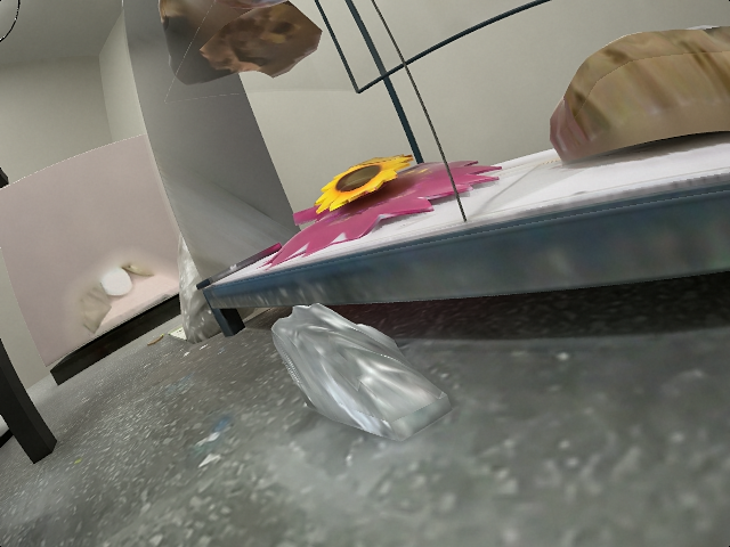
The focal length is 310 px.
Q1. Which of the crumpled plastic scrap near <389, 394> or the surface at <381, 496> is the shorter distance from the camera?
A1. Closer: the surface at <381, 496>

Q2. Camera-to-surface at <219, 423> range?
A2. 206 millimetres.

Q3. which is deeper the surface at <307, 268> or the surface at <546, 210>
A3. That's the surface at <307, 268>.

